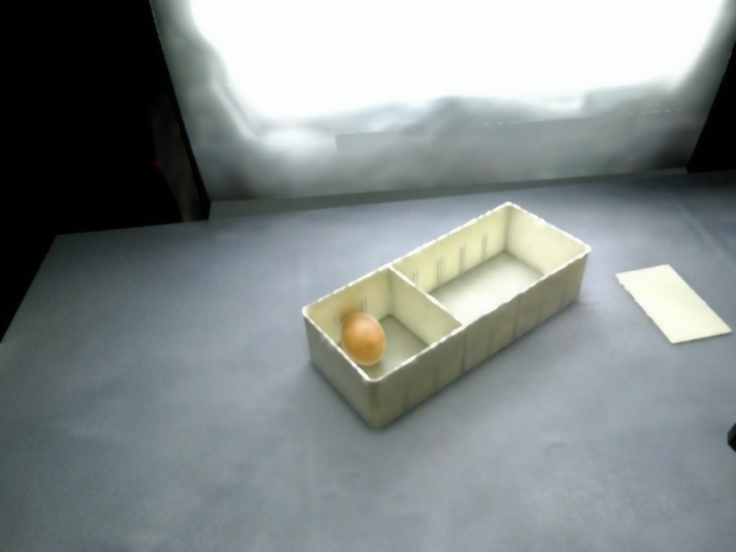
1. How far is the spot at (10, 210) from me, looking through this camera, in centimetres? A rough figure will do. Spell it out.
Ninety-seven centimetres
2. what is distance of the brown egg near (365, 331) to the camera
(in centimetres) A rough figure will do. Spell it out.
Fifty-seven centimetres
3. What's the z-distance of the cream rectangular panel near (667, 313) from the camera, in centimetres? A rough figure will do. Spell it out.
Sixty-three centimetres
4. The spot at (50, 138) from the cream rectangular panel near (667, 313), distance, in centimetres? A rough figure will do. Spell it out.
Ninety-three centimetres
